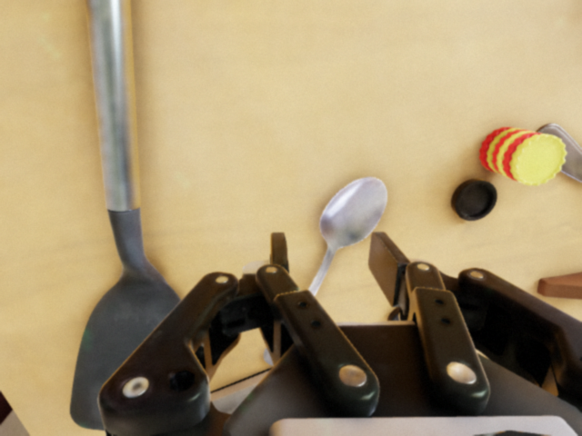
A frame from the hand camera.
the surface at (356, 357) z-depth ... 7.6 cm
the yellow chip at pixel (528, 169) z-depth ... 20.3 cm
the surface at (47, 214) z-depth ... 22.8 cm
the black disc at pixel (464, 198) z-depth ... 24.0 cm
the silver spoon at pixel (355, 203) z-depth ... 23.4 cm
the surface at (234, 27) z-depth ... 19.3 cm
